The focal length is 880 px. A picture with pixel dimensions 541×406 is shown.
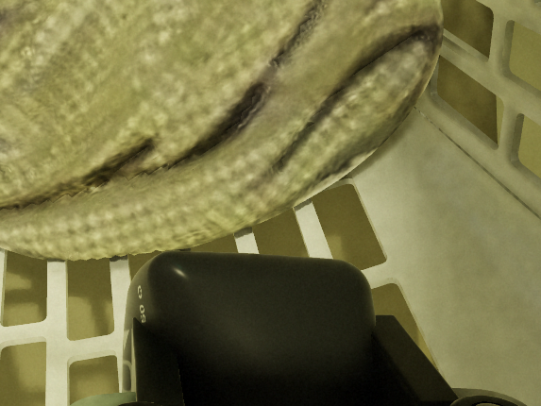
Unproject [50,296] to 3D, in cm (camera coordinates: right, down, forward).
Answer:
(-10.7, 4.6, 42.3)

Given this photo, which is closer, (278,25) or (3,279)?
(278,25)

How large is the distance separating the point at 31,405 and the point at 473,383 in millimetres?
366

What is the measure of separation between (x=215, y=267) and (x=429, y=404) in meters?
0.040

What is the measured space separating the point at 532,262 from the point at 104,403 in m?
0.270

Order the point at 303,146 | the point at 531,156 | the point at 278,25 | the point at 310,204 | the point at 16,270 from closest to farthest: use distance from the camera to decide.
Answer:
the point at 278,25 → the point at 303,146 → the point at 310,204 → the point at 531,156 → the point at 16,270

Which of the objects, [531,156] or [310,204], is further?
[531,156]

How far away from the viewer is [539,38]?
47.1 cm

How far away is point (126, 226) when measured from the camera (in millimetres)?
420

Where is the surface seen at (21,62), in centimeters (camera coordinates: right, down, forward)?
(-11.0, -6.2, 38.3)

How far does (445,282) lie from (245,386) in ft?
0.837

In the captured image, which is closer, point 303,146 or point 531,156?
point 303,146

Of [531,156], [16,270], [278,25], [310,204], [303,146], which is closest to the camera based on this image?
[278,25]

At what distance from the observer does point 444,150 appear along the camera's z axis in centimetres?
43.4

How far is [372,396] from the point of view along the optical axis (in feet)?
0.524

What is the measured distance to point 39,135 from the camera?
403mm

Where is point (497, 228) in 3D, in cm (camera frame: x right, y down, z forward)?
(9.5, 1.1, 39.3)

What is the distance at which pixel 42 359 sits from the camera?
595mm

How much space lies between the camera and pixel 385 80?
40.1 cm

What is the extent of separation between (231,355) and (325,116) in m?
0.271

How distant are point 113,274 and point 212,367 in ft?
0.954

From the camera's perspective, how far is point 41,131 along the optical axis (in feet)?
1.320

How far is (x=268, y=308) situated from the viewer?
151 millimetres
